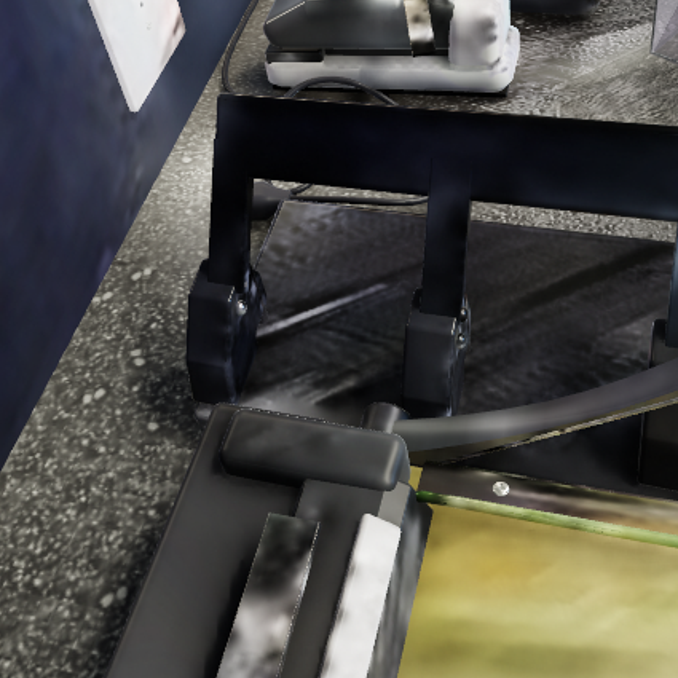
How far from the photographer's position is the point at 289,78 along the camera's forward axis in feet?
2.09

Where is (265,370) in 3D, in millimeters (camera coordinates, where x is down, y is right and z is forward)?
(16, -37, 476)

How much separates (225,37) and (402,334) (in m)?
0.33

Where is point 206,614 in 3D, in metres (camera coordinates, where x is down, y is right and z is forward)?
(0.101, -0.049, 0.354)

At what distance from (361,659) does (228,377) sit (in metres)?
0.17

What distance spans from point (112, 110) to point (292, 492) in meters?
0.28

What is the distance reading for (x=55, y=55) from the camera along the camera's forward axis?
1.606 feet

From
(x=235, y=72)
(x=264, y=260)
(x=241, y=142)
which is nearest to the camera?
(x=241, y=142)

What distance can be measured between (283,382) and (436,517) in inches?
4.81

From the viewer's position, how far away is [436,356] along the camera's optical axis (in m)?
0.42

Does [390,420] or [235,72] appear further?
[235,72]

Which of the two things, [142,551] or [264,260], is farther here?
[264,260]

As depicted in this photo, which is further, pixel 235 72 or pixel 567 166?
pixel 235 72

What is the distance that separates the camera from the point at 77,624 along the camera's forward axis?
431mm

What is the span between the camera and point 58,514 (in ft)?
1.54

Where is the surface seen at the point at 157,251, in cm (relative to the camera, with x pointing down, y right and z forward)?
(-5.3, -11.0, 57.2)

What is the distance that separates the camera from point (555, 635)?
0.34 meters

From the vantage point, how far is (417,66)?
60.8 cm

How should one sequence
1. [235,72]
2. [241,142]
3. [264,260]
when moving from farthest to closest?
[235,72]
[264,260]
[241,142]

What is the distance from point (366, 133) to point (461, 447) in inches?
5.63

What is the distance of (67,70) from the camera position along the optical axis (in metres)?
0.50

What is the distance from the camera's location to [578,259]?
19.50 inches

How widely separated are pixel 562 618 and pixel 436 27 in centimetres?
37.6
